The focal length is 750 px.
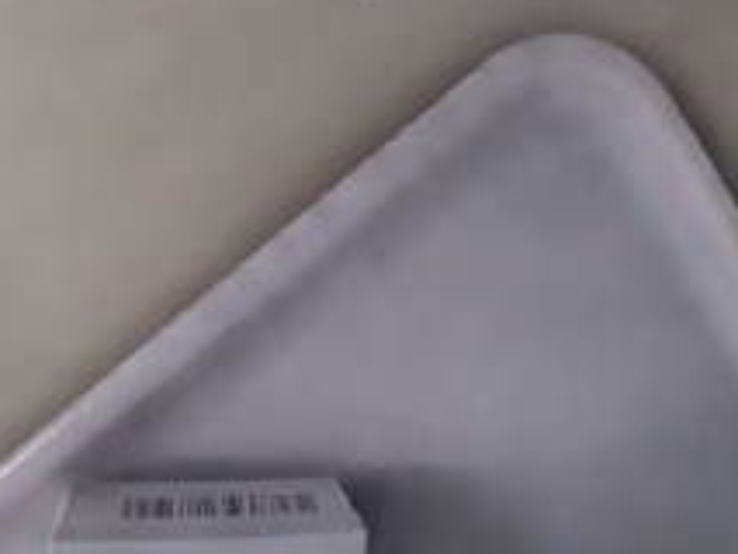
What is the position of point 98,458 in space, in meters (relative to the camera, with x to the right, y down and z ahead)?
(-0.058, 0.041, 0.153)

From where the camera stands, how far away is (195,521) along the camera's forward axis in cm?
13.5

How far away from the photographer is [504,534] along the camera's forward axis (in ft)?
0.580

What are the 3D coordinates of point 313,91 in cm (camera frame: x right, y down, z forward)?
(-1.2, -4.0, 15.8)

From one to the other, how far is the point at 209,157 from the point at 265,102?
0.017 m

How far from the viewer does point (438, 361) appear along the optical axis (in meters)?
0.168

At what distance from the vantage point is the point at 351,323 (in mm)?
163

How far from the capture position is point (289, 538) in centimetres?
13.3

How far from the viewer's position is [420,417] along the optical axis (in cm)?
16.9

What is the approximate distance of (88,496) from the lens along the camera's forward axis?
0.141 meters

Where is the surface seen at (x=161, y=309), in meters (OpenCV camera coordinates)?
(-0.045, 0.007, 0.159)

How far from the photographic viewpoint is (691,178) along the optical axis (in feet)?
0.539

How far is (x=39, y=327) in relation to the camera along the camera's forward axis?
0.505 ft
